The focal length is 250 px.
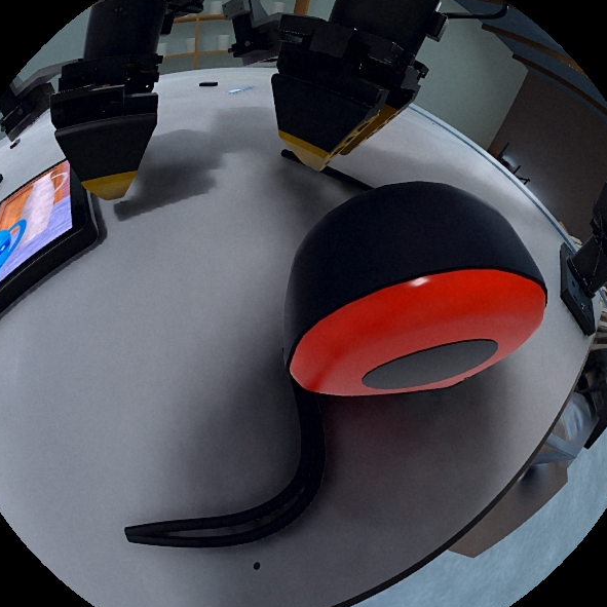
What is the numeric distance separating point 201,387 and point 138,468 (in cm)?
4.4

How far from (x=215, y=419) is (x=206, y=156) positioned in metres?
0.203

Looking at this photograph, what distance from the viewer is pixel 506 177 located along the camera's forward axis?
1.310 feet

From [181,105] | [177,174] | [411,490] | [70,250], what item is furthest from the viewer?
[181,105]

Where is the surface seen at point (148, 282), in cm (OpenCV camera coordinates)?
(-7.7, -1.0, 10.9)

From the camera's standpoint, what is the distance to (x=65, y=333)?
8.5 cm

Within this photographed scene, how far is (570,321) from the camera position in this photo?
0.164 meters

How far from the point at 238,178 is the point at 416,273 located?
0.559 feet

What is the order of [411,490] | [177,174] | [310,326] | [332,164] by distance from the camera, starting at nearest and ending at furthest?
1. [310,326]
2. [411,490]
3. [177,174]
4. [332,164]

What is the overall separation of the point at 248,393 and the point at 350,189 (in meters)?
0.165

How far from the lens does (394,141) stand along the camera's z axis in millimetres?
289

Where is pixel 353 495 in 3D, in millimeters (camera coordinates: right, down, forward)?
(19, 73, 75)

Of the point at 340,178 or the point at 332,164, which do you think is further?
the point at 332,164

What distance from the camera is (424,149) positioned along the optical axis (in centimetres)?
30.4

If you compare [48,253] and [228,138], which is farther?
[228,138]

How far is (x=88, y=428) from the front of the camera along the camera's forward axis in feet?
0.222

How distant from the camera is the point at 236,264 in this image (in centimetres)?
12.4

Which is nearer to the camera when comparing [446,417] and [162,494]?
[162,494]

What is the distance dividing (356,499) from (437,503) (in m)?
0.040

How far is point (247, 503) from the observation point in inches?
2.70

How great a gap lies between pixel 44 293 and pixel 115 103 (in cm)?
11.3

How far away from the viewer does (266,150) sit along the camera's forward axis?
0.656 feet

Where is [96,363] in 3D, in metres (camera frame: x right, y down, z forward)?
(-0.092, 0.026, 0.083)
